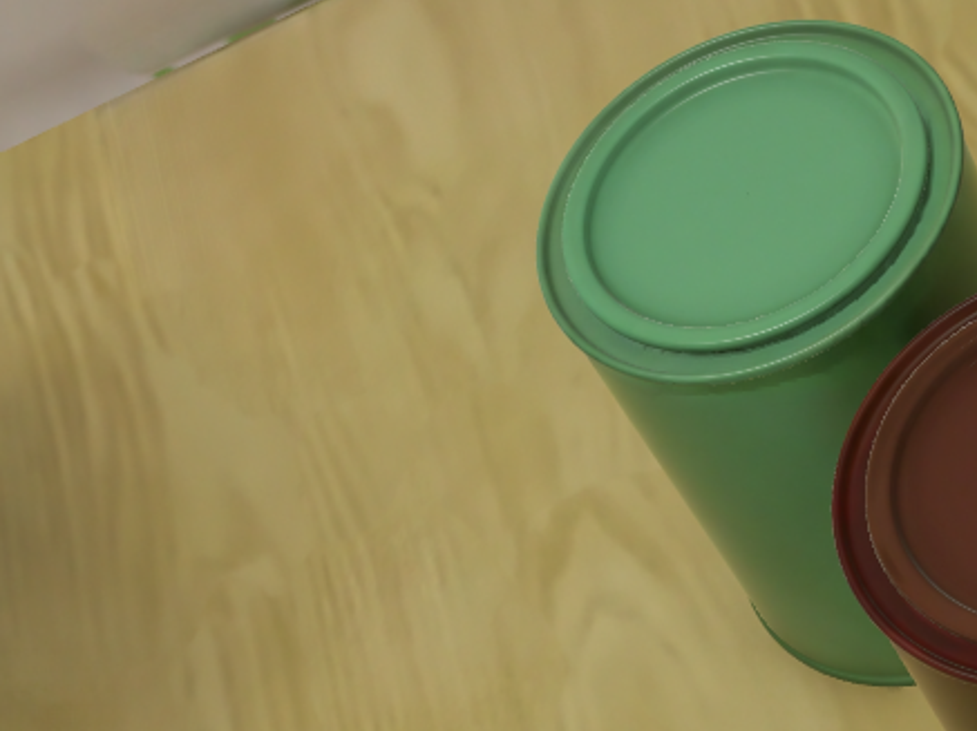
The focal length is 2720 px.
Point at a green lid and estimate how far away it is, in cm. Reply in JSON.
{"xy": [741, 233], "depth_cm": 61.3}
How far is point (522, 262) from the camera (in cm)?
83.1
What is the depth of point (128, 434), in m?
0.849
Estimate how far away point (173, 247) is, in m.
0.892
